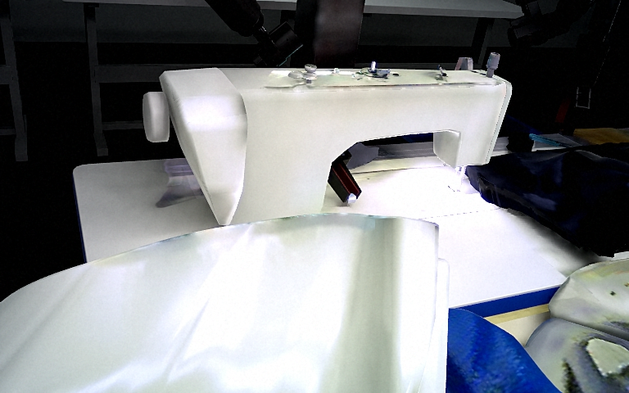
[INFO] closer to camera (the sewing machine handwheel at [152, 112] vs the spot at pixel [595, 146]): The sewing machine handwheel at [152, 112]
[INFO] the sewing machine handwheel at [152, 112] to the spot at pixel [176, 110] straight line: 54 mm
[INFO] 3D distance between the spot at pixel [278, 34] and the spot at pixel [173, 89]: 419 mm
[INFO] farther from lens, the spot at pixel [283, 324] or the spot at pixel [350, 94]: The spot at pixel [350, 94]
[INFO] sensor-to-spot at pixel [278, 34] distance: 1141 mm
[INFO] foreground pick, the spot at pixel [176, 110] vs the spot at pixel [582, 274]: The spot at pixel [176, 110]
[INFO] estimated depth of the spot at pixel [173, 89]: 782 mm
